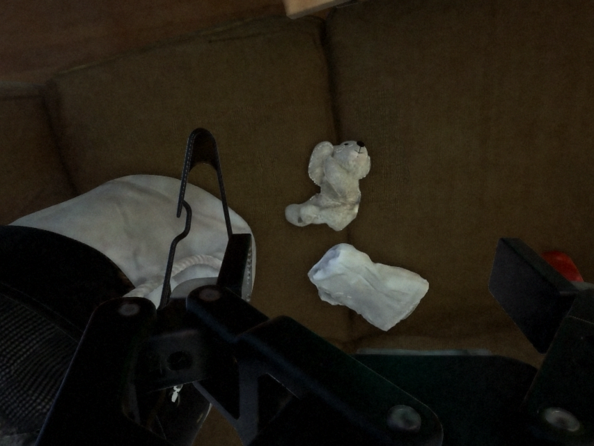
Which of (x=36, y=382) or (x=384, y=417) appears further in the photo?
(x=36, y=382)

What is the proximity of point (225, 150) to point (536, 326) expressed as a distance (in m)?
0.737

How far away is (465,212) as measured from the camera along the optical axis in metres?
0.795

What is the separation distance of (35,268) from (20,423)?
29.5cm

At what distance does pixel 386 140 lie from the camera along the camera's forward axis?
0.779 meters

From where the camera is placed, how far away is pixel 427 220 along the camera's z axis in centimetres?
81.2

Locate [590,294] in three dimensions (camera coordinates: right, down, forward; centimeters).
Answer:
(7.6, 1.8, 11.8)

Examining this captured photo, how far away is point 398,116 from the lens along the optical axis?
76.0 centimetres

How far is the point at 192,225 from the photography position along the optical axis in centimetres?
72.0

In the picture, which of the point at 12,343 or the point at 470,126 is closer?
the point at 12,343

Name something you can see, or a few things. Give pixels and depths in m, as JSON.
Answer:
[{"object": "white cloth", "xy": [392, 298], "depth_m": 0.829}, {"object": "black hanger", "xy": [206, 153], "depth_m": 0.567}, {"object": "white toy", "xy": [349, 160], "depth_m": 0.763}]

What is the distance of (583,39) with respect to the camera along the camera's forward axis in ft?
2.207

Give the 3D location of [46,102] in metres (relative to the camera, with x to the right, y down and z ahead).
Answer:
(-0.473, -0.226, 0.855)

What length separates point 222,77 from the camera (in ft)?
2.578

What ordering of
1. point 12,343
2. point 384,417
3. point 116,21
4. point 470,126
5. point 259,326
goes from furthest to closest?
point 116,21 > point 470,126 > point 12,343 > point 259,326 > point 384,417

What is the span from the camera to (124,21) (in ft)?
4.211

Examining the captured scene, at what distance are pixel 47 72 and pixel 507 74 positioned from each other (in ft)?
4.225

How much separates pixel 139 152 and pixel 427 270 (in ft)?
1.905
